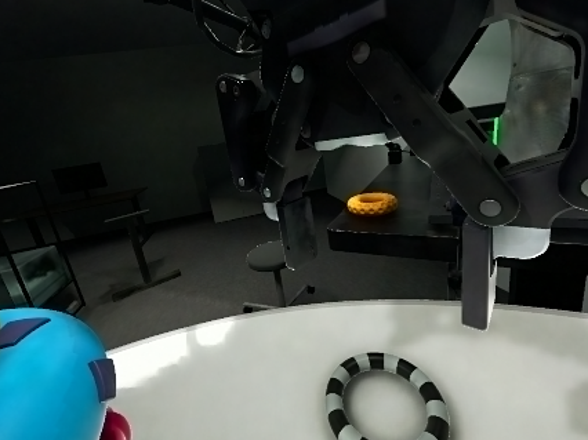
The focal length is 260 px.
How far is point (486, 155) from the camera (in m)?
0.074
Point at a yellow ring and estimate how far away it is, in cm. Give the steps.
Pixel: (359, 204)
Opposite edges: (348, 204), (397, 204)
Apparent size = 397 - 348 = 49 px
Real size: about 8.3 cm
Depth = focal length * real size / apparent size = 260 * 8.3 / 49 = 44.0 cm
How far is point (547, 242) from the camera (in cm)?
7.1
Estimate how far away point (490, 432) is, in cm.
12.4
